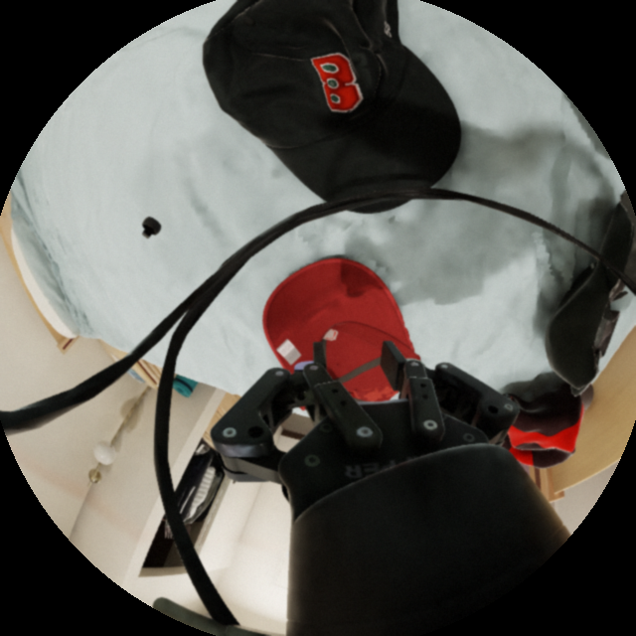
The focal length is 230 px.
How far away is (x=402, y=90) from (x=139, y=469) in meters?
1.974

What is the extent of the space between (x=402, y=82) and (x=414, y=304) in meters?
0.201

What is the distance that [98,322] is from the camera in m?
0.555

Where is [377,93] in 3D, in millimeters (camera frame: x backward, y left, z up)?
(-99, -40, 152)

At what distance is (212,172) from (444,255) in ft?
0.810

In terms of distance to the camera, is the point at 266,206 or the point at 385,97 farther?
the point at 266,206

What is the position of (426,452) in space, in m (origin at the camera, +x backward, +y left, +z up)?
(-0.065, -0.038, -0.047)

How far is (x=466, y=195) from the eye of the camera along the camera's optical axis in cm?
8.1

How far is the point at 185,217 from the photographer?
0.228m

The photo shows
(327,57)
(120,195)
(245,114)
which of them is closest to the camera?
(327,57)

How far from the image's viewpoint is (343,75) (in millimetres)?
95

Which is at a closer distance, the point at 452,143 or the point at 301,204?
the point at 452,143

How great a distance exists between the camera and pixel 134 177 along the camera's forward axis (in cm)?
20.3

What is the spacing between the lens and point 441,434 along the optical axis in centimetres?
6.6

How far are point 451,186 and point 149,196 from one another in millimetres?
348

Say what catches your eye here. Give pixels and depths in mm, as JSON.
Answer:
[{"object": "black cap", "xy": [566, 336], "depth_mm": 125}]

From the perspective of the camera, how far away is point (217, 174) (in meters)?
0.190

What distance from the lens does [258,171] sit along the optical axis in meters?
0.196
